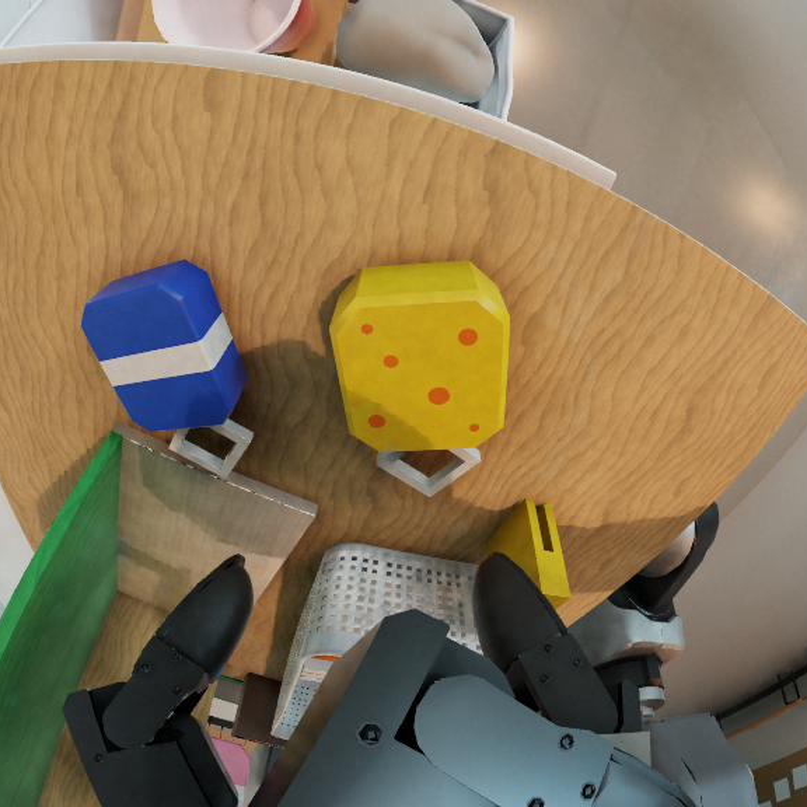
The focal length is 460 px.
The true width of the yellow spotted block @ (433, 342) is 5 centimetres.
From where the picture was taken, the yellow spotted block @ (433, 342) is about 11 centimetres away.
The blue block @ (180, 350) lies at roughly 13 centimetres from the camera.
